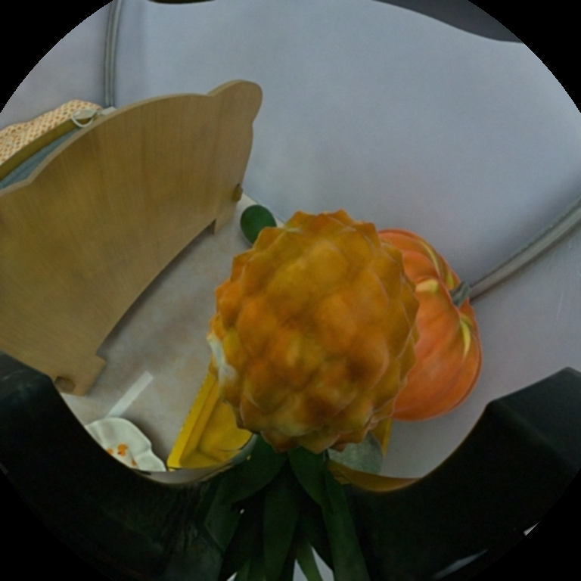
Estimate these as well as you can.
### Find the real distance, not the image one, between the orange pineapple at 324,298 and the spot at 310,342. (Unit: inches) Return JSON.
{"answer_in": 0.5}

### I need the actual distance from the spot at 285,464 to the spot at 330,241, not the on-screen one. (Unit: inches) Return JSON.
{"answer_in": 3.4}

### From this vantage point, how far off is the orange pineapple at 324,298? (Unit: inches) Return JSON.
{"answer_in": 2.6}

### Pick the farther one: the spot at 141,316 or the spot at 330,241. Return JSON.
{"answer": "spot at 141,316"}

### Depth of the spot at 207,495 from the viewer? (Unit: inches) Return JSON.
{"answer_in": 1.8}

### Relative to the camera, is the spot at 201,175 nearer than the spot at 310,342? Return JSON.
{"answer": false}

